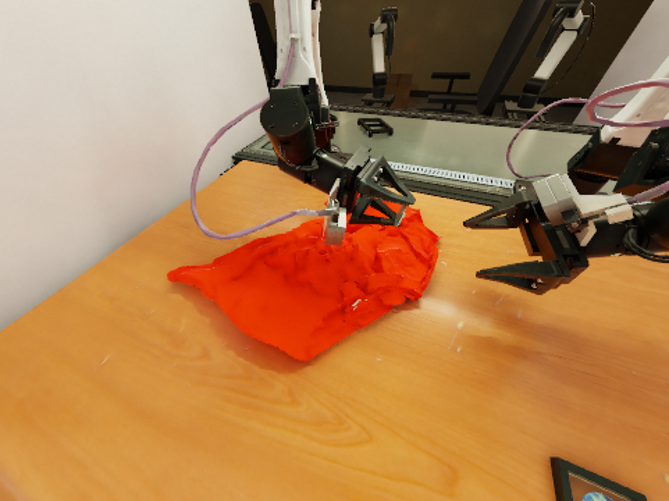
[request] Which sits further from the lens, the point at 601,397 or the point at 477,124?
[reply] the point at 477,124
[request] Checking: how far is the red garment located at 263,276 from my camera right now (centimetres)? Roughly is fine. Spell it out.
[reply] forty-one centimetres
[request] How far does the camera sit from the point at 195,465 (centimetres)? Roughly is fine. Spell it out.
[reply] twenty-six centimetres
